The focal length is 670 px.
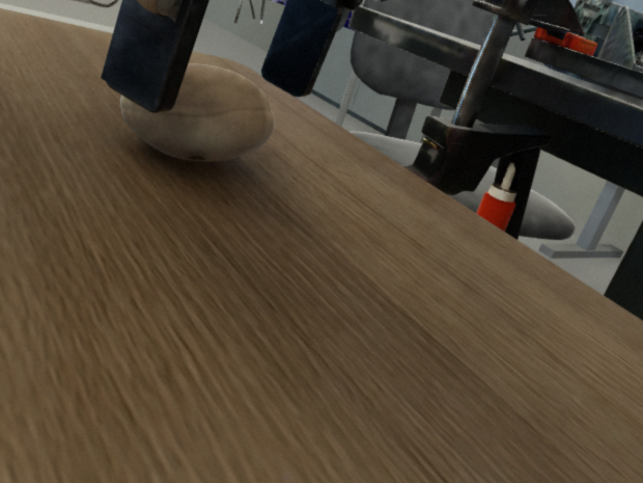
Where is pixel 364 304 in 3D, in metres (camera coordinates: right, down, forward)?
(0.011, 0.017, 0.176)

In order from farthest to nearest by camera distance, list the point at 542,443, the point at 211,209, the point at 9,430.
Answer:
the point at 211,209 → the point at 542,443 → the point at 9,430

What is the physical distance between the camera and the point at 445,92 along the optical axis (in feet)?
1.828

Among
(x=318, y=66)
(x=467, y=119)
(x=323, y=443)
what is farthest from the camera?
(x=467, y=119)

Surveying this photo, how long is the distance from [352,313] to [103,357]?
0.068 m

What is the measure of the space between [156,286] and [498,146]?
326mm

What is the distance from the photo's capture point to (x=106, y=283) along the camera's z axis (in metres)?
0.145

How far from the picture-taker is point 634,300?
0.407 meters

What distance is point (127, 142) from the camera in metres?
0.235

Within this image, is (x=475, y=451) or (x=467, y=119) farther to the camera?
(x=467, y=119)

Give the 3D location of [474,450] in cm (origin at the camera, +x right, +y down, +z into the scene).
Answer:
(3.0, 4.1, 13.2)

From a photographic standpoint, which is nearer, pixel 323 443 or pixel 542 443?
pixel 323 443

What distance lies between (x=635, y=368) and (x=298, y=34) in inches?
6.71

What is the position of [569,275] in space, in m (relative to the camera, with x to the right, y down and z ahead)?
(0.096, 0.013, 0.257)

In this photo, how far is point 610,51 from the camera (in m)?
0.466

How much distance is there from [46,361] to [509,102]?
455mm

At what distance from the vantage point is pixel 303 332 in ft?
0.502

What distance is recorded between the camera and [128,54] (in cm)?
18.6

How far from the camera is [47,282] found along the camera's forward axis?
13.8 cm

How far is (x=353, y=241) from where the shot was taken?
217mm

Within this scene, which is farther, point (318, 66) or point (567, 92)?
point (567, 92)

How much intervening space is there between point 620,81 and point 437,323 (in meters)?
0.275

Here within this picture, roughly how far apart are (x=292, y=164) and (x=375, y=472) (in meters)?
0.176
